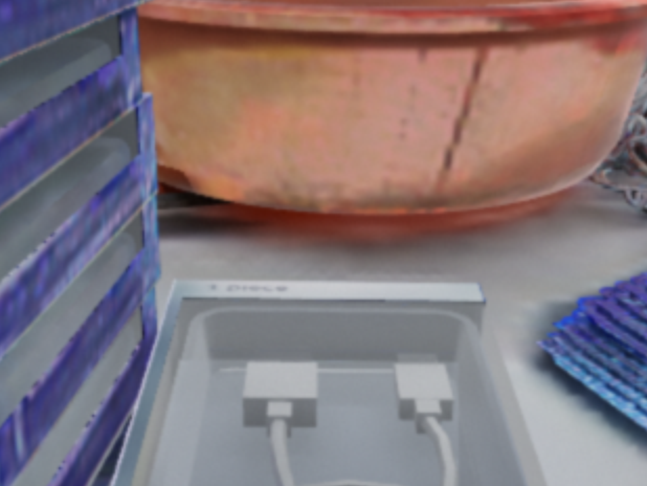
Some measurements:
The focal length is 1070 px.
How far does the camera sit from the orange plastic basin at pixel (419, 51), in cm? About 45.7 centimetres from the camera.
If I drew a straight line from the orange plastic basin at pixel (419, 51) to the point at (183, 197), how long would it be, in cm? Somewhere around 15.5 centimetres.
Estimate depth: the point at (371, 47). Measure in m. Estimated at 0.455 metres.
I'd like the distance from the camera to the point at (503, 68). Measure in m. Looks like 0.471 metres.
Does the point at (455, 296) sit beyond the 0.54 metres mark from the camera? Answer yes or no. No
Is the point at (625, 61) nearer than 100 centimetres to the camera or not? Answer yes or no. Yes
